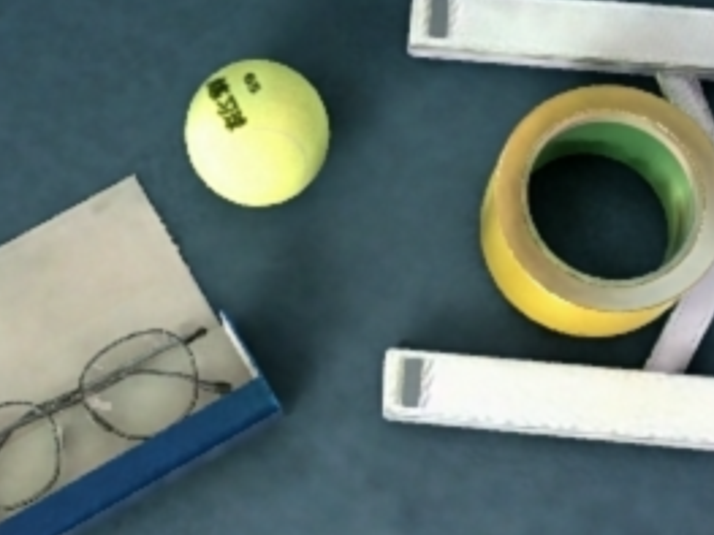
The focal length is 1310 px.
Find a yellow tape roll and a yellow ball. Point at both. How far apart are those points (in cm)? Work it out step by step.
Yellow tape roll: pixel (677, 145), depth ≈ 59.3 cm
Yellow ball: pixel (251, 150), depth ≈ 57.8 cm
Offset across the image ≈ 19.2 cm
Depth offset = 59.3 - 57.8 = 1.5 cm
Straight-line distance = √(offset across the image² + depth offset²) = √(19.2² + 1.5²) = 19.3 cm
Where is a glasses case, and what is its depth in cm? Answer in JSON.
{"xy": [74, 283], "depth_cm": 62.3}
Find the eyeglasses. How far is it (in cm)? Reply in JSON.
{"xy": [120, 389], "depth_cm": 59.5}
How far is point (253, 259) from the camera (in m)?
0.63
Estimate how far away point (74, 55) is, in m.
0.65
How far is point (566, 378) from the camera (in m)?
0.60
